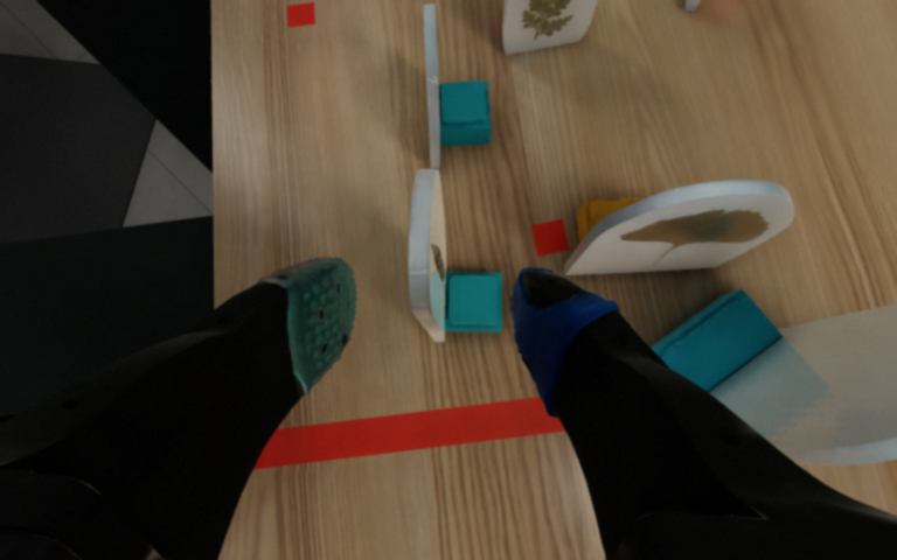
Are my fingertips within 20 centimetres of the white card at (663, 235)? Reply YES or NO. YES
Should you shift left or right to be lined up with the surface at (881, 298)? right
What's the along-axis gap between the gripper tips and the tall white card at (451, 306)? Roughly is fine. 0.08 metres
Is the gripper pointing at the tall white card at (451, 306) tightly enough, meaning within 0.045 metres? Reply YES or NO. NO
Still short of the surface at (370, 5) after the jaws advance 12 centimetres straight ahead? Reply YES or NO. YES
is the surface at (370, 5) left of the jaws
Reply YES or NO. YES
